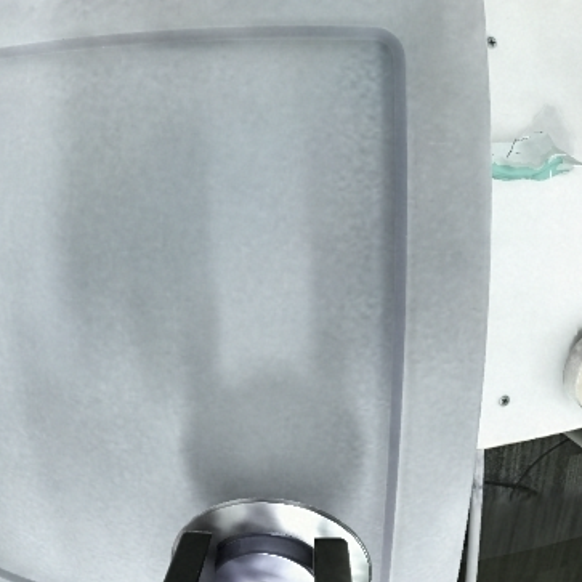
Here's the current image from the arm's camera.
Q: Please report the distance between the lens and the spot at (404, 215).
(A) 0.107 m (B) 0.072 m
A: (A) 0.107 m
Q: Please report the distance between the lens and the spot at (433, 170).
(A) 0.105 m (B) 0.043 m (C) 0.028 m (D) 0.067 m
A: (A) 0.105 m
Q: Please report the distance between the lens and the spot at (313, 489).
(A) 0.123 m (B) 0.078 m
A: (A) 0.123 m
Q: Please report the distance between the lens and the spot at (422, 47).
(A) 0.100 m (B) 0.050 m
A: (A) 0.100 m
